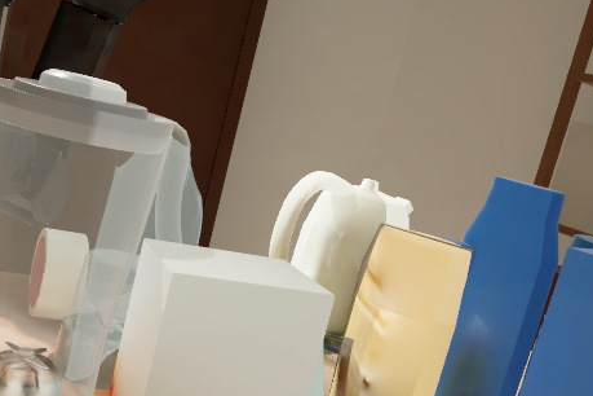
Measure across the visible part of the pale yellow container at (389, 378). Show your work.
Physical size ≈ 8.8 cm
Edges: (341, 344), (441, 370)
Size in the image = √((441 - 341)² + (370 - 344)²) = 103 px
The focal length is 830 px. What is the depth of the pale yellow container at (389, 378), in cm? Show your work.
Depth = focal length · physical size / size in the image = 830 · 8.8 / 103 = 70.9 cm
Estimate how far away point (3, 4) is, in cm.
125.5
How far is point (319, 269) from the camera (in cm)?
104.3
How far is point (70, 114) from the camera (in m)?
0.541
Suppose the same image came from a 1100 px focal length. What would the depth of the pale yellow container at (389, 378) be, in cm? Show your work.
Depth = focal length · physical size / size in the image = 1100 · 8.8 / 103 = 94.0 cm
